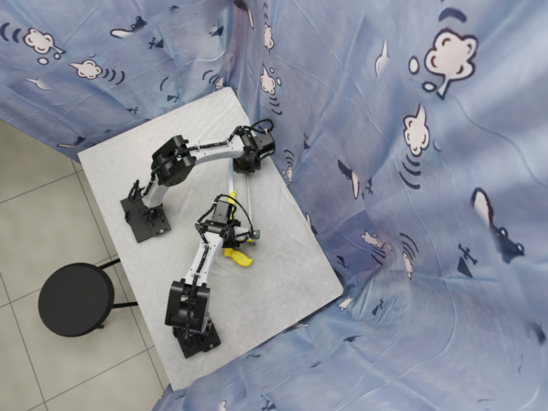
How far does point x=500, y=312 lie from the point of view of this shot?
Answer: Approximately 16.3 inches.
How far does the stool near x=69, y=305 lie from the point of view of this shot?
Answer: Approximately 51.5 inches.
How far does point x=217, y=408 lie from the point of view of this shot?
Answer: Approximately 28.8 inches.
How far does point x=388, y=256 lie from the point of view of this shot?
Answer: Approximately 33.4 inches.
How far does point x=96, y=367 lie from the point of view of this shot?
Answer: Approximately 66.3 inches.
